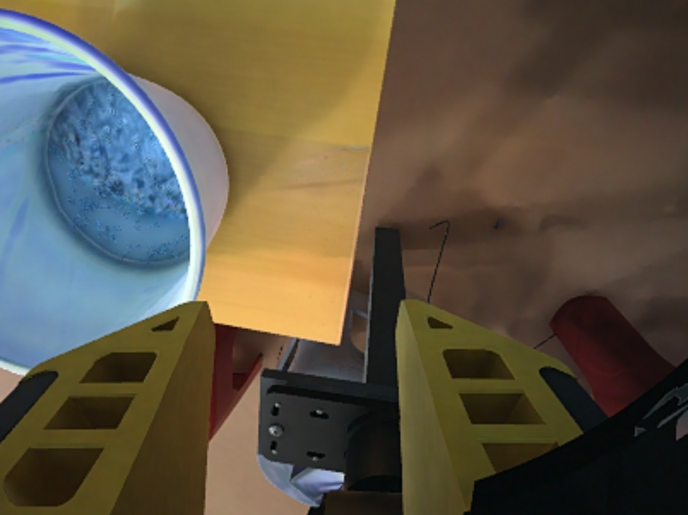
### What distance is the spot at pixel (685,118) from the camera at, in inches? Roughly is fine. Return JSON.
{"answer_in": 29}

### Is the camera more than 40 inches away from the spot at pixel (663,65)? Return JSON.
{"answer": false}

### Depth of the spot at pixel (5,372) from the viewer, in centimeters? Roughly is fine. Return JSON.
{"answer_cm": 102}

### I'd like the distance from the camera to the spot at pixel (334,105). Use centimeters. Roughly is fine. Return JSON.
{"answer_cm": 28}

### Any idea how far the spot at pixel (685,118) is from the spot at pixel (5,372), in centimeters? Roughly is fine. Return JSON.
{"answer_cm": 142}

